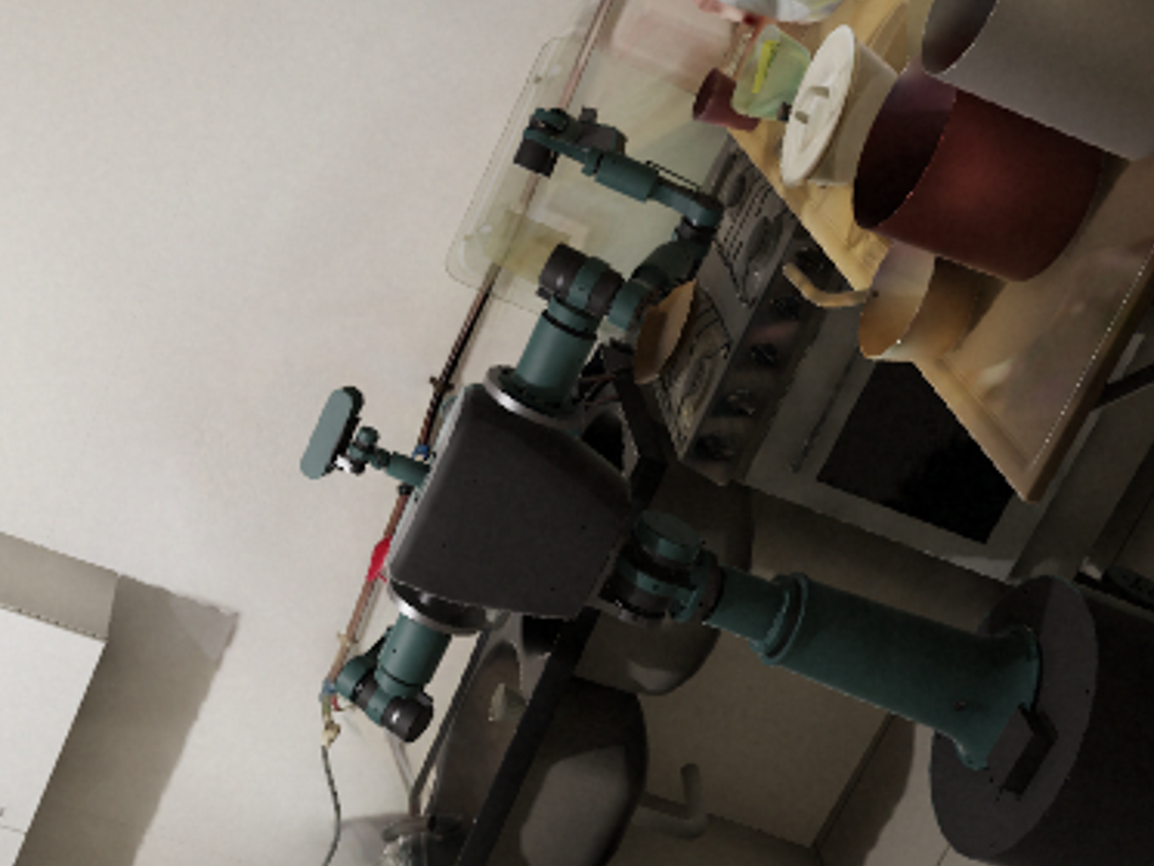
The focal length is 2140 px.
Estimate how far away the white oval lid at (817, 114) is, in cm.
302.3
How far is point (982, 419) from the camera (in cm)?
241.0
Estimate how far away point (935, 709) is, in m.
3.439
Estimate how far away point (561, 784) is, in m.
3.891
